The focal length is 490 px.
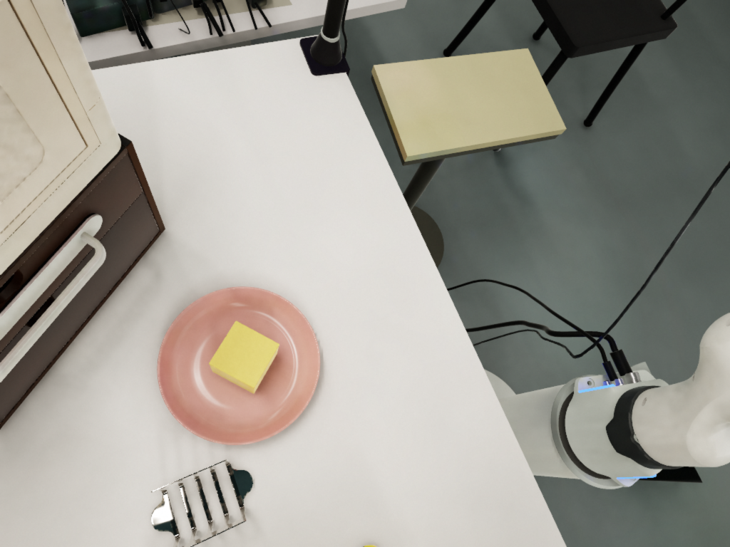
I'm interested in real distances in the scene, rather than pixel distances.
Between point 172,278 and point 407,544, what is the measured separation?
0.46m

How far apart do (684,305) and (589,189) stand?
0.54m

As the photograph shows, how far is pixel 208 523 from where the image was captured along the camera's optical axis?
568 mm

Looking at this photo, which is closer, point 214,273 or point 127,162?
point 127,162

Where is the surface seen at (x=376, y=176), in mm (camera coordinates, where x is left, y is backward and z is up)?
(-18, -780, 154)

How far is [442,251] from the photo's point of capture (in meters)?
1.61

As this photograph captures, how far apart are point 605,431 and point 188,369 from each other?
2.049ft

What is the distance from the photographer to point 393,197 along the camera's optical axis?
77.3 cm

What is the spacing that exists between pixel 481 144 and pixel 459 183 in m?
0.80

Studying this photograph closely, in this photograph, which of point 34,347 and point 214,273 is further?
point 214,273

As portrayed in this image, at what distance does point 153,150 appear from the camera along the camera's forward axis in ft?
2.34

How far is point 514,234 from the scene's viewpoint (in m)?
1.72

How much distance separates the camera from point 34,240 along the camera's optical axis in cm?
43.5

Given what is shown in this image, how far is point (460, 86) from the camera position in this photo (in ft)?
3.22

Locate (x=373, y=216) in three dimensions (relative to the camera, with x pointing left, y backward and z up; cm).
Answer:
(-1.3, -75.5, 8.8)

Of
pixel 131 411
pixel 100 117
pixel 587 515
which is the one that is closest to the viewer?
pixel 100 117

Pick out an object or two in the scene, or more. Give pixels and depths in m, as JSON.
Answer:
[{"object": "pale yellow side table", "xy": [455, 92], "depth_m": 0.972}, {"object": "yellow cube", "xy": [247, 352], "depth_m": 0.580}, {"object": "dark brown drawer box", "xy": [41, 320], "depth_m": 0.451}, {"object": "chair", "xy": [636, 22], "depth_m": 1.481}, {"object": "silver metal rack", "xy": [244, 482], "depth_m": 0.590}]

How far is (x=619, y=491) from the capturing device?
148.7 cm
